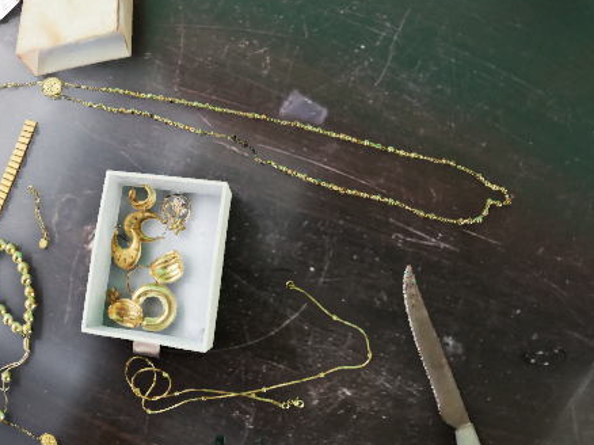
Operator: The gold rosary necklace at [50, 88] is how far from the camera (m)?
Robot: 0.24 metres.
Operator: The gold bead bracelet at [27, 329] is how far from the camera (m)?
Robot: 0.21 metres.
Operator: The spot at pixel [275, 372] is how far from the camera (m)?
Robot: 0.23 metres.
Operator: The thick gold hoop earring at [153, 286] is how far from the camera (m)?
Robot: 0.22 metres.
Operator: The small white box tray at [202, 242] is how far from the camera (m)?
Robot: 0.23 metres.
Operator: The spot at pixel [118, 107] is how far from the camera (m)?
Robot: 0.24 metres.
